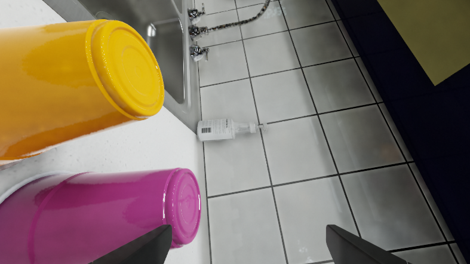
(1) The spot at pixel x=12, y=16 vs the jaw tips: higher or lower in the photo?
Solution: higher
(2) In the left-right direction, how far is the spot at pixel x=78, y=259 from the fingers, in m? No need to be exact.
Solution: 0.11 m left
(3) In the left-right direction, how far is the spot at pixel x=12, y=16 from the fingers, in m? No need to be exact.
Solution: 0.20 m left
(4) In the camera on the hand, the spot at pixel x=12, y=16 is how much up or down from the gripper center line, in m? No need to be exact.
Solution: 0.15 m up
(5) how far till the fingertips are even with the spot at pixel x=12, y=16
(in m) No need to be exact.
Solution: 0.06 m
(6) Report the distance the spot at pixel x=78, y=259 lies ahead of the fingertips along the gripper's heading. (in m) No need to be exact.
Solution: 0.02 m
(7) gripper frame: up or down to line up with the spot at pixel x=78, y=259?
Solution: down
